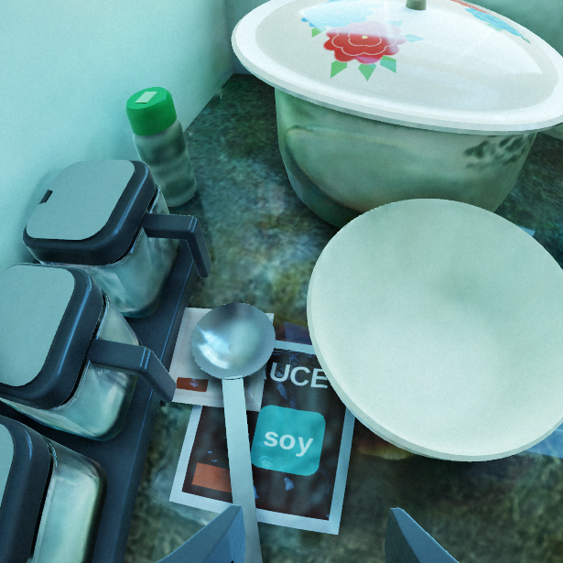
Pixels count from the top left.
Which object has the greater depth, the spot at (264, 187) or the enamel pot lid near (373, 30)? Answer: The spot at (264, 187).
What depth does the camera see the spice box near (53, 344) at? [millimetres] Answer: ~187 mm.
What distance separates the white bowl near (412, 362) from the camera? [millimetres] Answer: ~265 mm.
